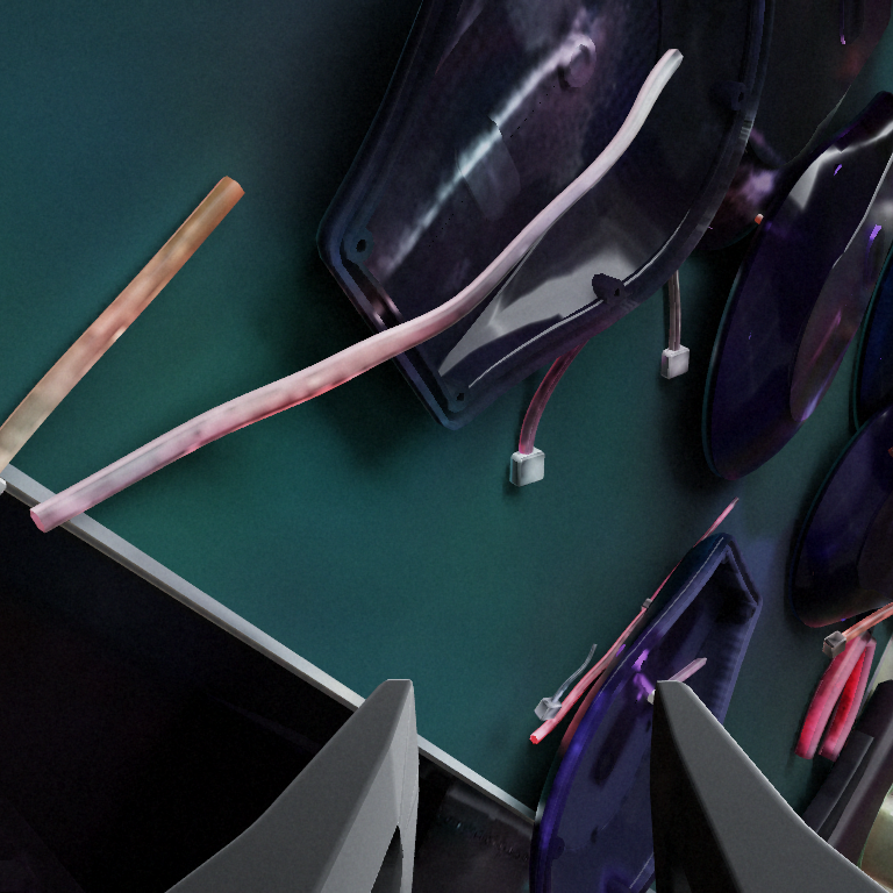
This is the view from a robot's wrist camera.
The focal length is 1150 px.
What is the spot at (206,114)'s position relative to the fingertips, in the tool frame, in centimeters? No need to be exact. Just the number. Count right and up and forward as positive.
Answer:
(-5, 5, 7)
Estimate the straight-line distance from the gripper tips to the pink handled pliers at (861,652). Give it in centimeters. No need to be exact. Just the number.
Answer:
40
Tell me the along-axis distance from the gripper's tips to the purple plastic shell at (841,233). Give it in centimeters. No need to be exact. Just the number.
Answer:
20
Where does the purple plastic shell at (841,233) sit laterally compared with the fingertips, in centimeters? No need to be exact. Just the number. Use signs: + is right.
Answer:
8
